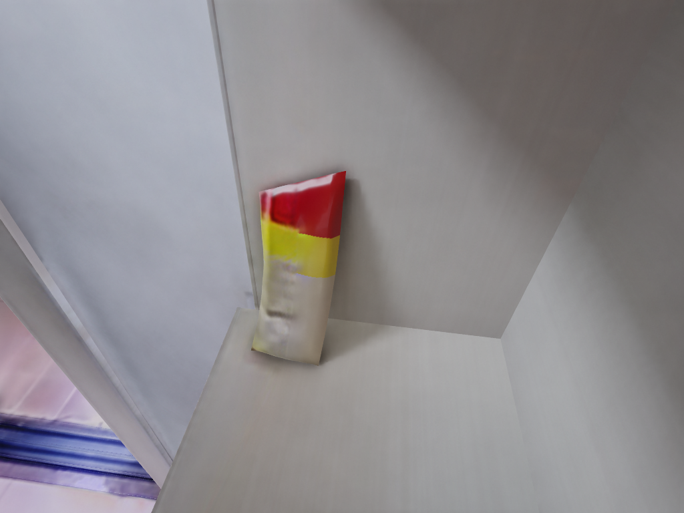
Q1. Give me the direct distance from the surface at (290, 297) to the surface at (281, 267). Answer in centimeters. Format: JSON
A1. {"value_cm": 3.0}

Q2. At what distance from the camera does the surface at (290, 297) appear, in centimeters? Format: JSON
A2. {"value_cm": 35.4}

Q3. How far back from the lens is the surface at (319, 182), in centimeters? Format: JSON
A3. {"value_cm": 31.1}

Q4. What's the range from the camera to the surface at (328, 282), in centimeters? Format: JSON
A4. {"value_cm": 34.4}

